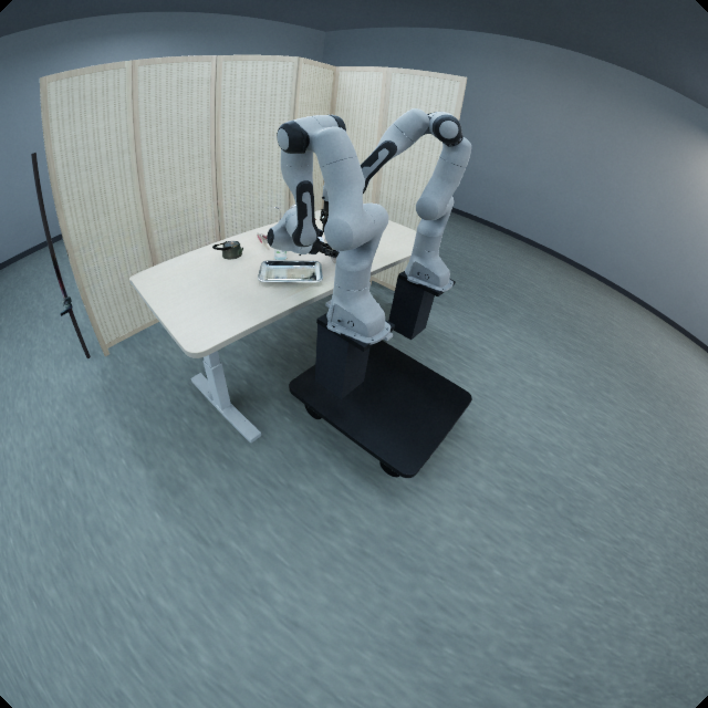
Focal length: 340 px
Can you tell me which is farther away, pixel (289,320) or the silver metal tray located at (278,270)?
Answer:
pixel (289,320)
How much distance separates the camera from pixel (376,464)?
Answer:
5.0 ft
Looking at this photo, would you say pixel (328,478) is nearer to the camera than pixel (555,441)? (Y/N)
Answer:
Y
